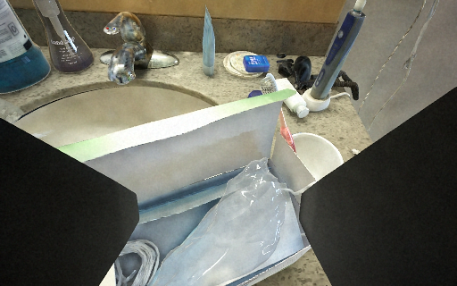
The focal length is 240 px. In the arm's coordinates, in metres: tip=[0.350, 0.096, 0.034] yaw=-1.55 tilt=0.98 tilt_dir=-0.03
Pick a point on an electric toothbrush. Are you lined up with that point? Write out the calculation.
Electric toothbrush: pixel (319, 85)
Where the gripper would land, going straight down: (211, 268)
Error right in the picture ≈ 0.178 m
Error up in the picture ≈ 0.306 m
Picture right, in the arm's axes = (cos(yaw), sin(yaw)) = (cos(-1.55), sin(-1.55)) = (0.021, -1.000)
Picture up, in the arm's axes = (-sin(yaw), cos(yaw)) = (1.000, 0.021)
Move = error right * picture right + error up * picture up = 0.178 * (0.021, -1.000) + 0.306 * (1.000, 0.021) = (0.310, -0.172) m
Goal = tip + move = (0.350, 0.096) + (0.310, -0.172) = (0.660, -0.076) m
Length of the move = sqrt(0.310^2 + (-0.172)^2) = 0.355 m
Lined up (within 0.02 m)? 0.355 >= 0.02, so no
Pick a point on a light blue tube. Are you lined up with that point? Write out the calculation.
Light blue tube: pixel (208, 37)
Where the gripper would land, going straight down: (211, 268)
Error right in the picture ≈ -0.023 m
Error up in the picture ≈ 0.382 m
Picture right, in the arm's axes = (cos(yaw), sin(yaw)) = (cos(-1.55), sin(-1.55)) = (0.021, -1.000)
Picture up, in the arm's axes = (-sin(yaw), cos(yaw)) = (1.000, 0.021)
Move = error right * picture right + error up * picture up = -0.023 * (0.021, -1.000) + 0.382 * (1.000, 0.021) = (0.382, 0.031) m
Goal = tip + move = (0.350, 0.096) + (0.382, 0.031) = (0.732, 0.127) m
Length of the move = sqrt(0.382^2 + 0.031^2) = 0.383 m
Lined up (within 0.02 m)? 0.383 >= 0.02, so no
